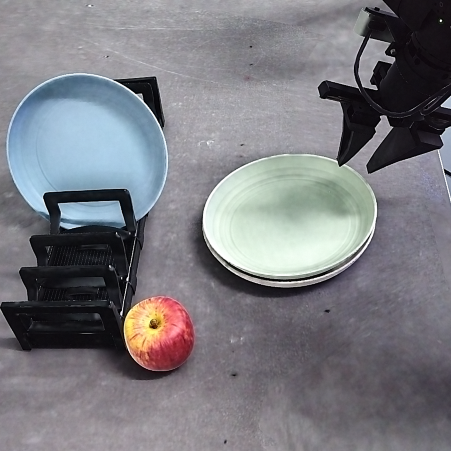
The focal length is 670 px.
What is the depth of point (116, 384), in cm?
69.0
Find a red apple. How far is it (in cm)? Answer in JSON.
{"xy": [157, 347], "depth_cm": 64.4}
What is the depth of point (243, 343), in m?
0.701
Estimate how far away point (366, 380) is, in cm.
65.0
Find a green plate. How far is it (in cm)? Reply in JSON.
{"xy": [307, 234], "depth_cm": 76.7}
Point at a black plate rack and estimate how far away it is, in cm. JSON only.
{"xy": [58, 312], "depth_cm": 67.9}
